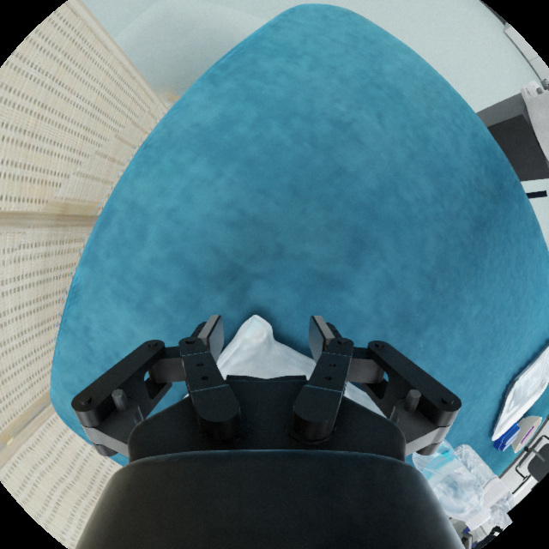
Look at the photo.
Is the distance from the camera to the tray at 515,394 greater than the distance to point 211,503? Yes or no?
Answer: yes
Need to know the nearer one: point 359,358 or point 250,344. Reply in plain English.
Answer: Between point 359,358 and point 250,344, the one closer to the camera is point 359,358.
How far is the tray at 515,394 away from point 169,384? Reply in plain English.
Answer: The 3D distance between the tray at 515,394 and point 169,384 comes to 59.6 cm.
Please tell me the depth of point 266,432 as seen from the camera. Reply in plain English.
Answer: Point 266,432 appears at a camera distance of 5.6 cm.
